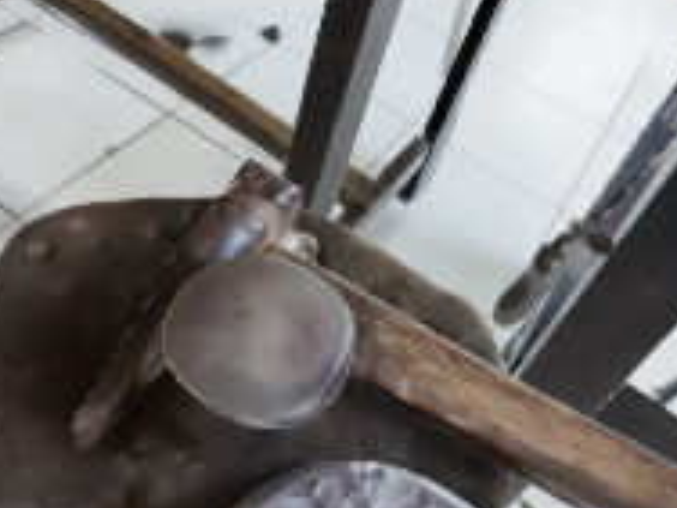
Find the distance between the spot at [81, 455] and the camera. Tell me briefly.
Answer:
The camera is 0.25 m from the spot at [81, 455].
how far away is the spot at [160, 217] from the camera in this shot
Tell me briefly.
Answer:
The camera is 0.30 m from the spot at [160, 217].
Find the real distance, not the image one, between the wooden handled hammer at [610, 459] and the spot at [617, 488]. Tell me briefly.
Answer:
Around 0.01 m, point to point.
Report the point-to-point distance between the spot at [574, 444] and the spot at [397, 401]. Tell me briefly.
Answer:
Roughly 0.06 m.
